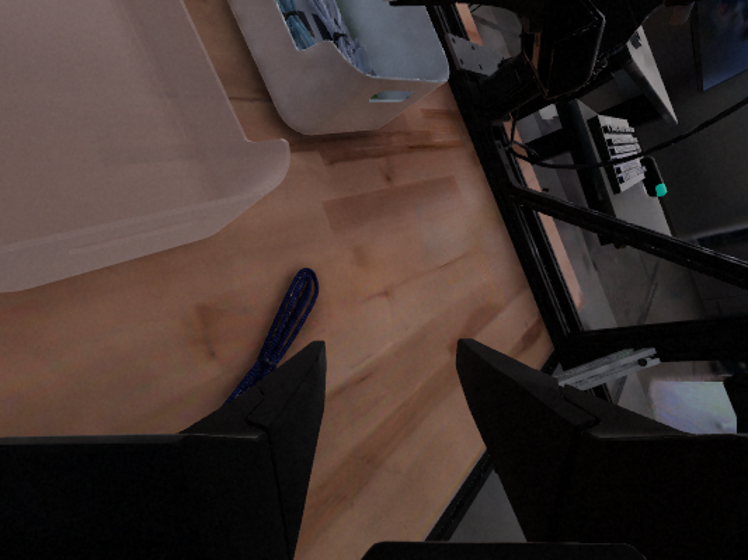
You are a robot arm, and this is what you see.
**Question:** What's the approach-axis offset to the blue bundled cord at (257, 369) from the fingertips? No need to be exact. Reply in plain English.
**Answer:** Along where the gripper points, the separation between its tips and the blue bundled cord at (257, 369) is 7 centimeters.

**Question:** Sighting down the gripper, is the blue bundled cord at (257, 369) within 4 centimeters of that line? Answer yes or no.
**Answer:** No.

**Question:** Say whether I should move up or down, in my camera's view, to point at the surface at (410, 382). Reply in plain English.
**Answer:** For the jaws to point directly at the surface at (410, 382), the camera frame direction is down.

**Question:** Identify whether the surface at (505, 281) is left or right of the gripper in the image. Reply in plain English.
**Answer:** To bring the tool in line with the surface at (505, 281), nudge it right.

**Question:** Estimate how much forward motion is left before the fingertips draw level with the surface at (410, 382). No need to be exact. Reply in plain English.
**Answer:** In the gripper's forward direction, the gap from the tips to the surface at (410, 382) measures 14 centimeters.

